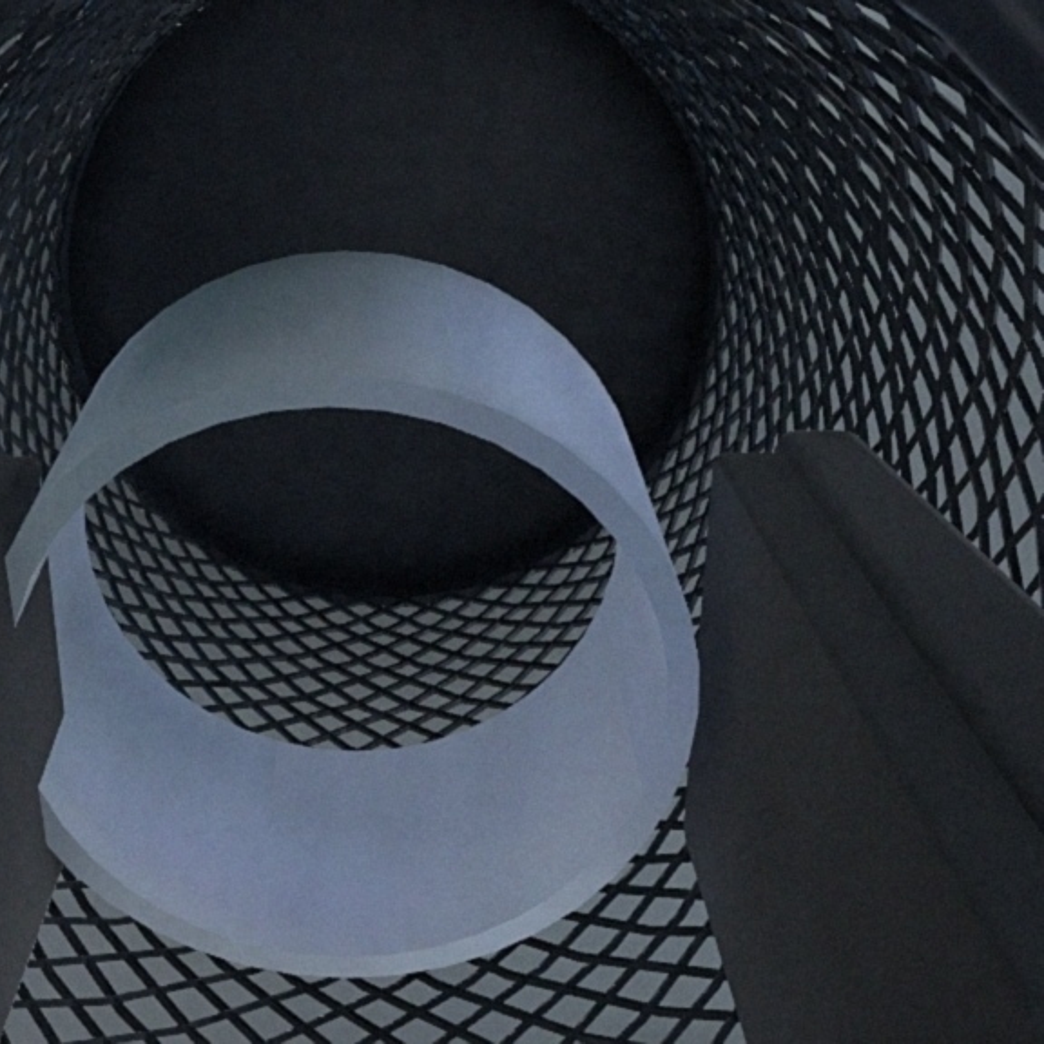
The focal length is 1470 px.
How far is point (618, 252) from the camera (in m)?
0.163
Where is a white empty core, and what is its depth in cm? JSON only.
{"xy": [354, 832], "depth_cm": 8.6}
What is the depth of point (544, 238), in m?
0.162
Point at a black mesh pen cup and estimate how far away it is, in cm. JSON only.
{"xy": [551, 176], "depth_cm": 16.0}
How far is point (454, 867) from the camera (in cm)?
8.2
